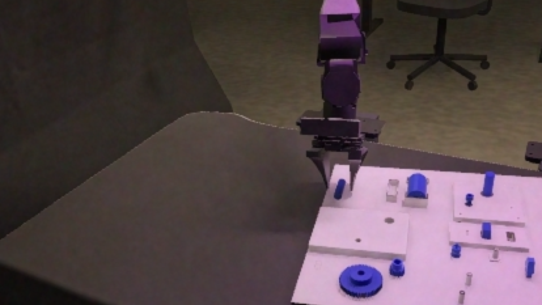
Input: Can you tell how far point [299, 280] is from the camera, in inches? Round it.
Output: 31in
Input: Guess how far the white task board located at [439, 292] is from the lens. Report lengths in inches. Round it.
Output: 29in
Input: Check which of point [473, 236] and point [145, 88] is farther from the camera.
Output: point [145, 88]
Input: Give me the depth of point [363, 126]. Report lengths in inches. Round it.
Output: 48in
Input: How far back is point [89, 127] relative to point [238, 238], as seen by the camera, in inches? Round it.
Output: 36in
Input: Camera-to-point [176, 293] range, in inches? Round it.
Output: 31in
